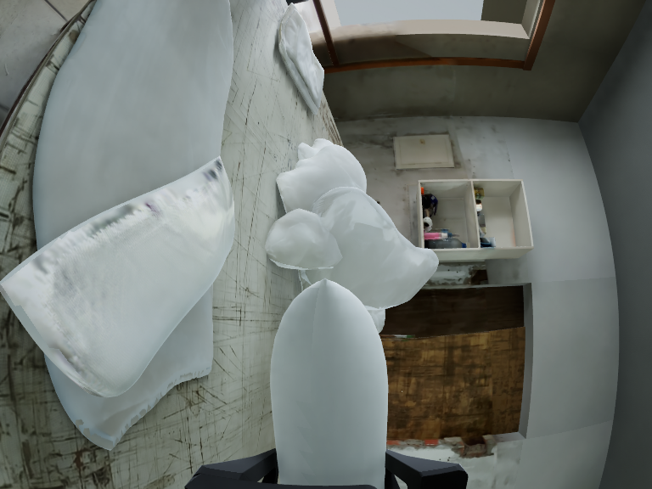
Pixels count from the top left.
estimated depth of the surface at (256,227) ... 66.9 centimetres
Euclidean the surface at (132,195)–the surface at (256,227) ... 36.6 centimetres
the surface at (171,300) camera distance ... 29.5 centimetres
